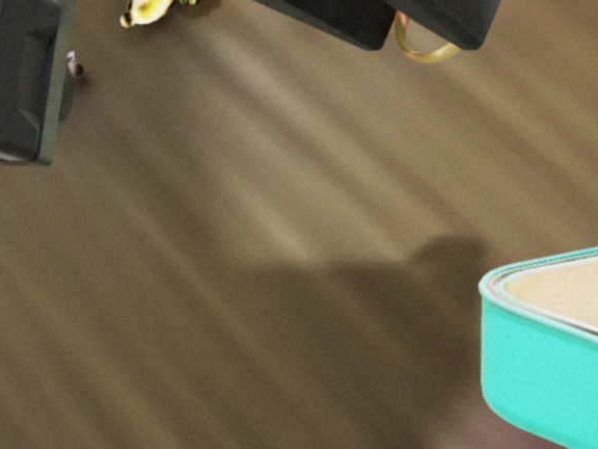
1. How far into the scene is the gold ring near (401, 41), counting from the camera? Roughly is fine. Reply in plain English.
The distance from the camera to the gold ring near (401, 41) is 0.54 meters.
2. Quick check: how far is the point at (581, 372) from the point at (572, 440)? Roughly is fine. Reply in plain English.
The distance of the point at (581, 372) from the point at (572, 440) is about 0.01 meters.
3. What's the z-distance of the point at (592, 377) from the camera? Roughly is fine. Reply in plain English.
The distance between the lens and the point at (592, 377) is 0.42 meters.
